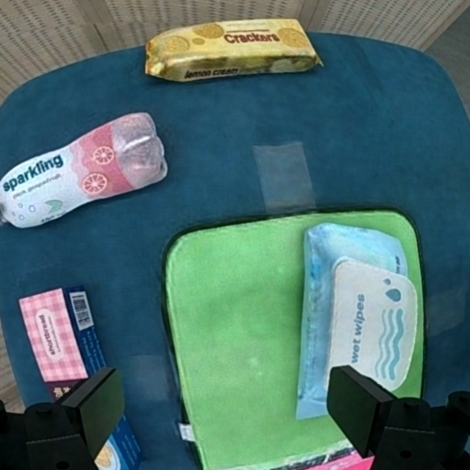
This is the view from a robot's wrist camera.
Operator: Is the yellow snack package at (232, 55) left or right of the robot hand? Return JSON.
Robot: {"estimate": "right"}
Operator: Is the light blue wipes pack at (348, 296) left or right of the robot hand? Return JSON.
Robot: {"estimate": "right"}
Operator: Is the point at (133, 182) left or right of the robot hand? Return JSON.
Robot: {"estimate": "left"}
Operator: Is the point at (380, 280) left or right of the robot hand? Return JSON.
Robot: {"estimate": "right"}
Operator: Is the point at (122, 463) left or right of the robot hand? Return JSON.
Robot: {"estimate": "left"}
